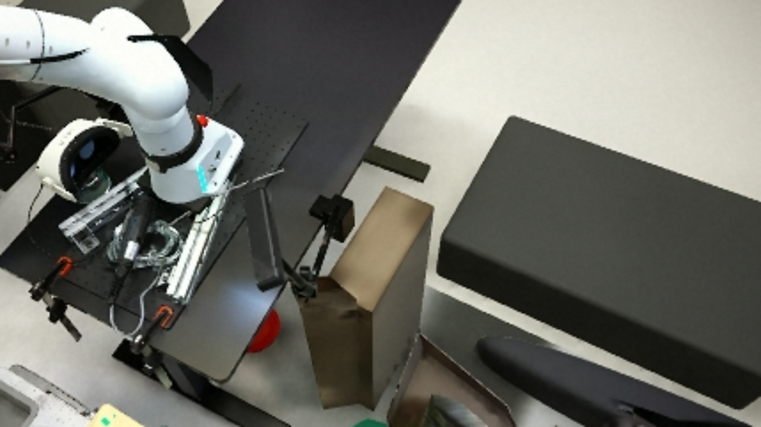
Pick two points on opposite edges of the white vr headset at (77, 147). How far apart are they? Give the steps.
Actual size ≈ 10.9 cm
Edges: (59, 133), (99, 166)
Size in the image = √((99 − 59)² + (166 − 133)²) = 52 px
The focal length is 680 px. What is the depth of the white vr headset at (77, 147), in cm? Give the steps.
Depth = focal length × actual size ÷ size in the image = 680 × 10.9 ÷ 52 = 142.5 cm
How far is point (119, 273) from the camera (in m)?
1.370
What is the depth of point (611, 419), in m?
1.741
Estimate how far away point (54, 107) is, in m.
2.380
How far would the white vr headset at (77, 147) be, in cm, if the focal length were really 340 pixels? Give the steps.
Depth = focal length × actual size ÷ size in the image = 340 × 10.9 ÷ 52 = 71.3 cm
